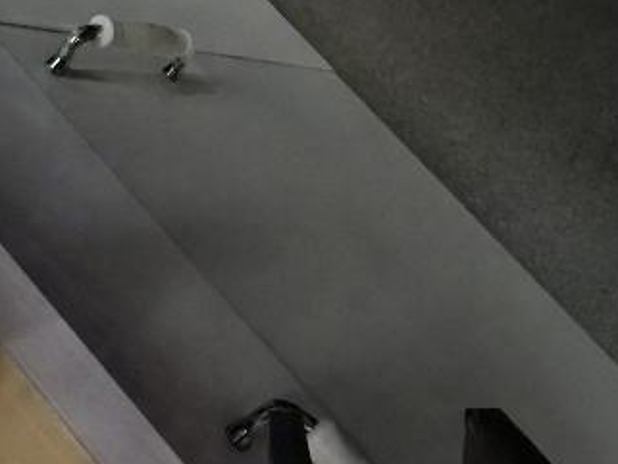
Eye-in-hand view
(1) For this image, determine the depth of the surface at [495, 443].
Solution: 149mm
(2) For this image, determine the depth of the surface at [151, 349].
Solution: 277mm
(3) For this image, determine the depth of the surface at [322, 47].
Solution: 1060mm
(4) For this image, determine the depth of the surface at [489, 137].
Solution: 1009mm
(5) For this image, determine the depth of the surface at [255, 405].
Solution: 301mm
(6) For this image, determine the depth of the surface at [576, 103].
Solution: 972mm
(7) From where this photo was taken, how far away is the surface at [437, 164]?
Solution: 1033mm
